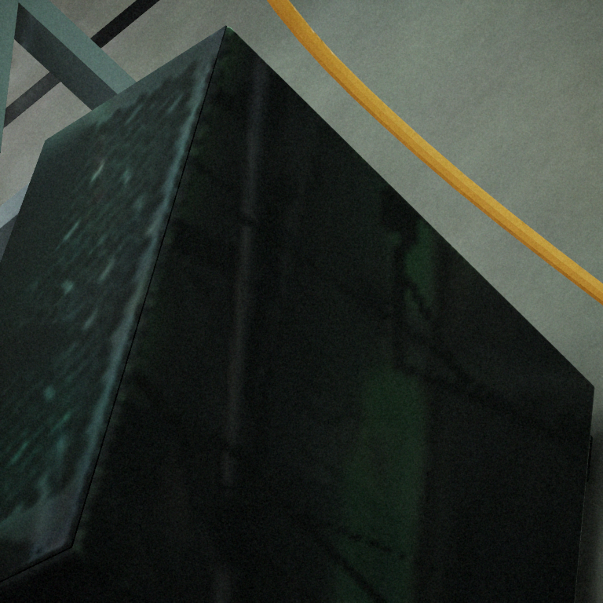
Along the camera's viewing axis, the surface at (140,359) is 1.72 m out.
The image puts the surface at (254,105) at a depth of 1.98 m.
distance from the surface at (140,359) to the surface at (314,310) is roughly 0.24 m
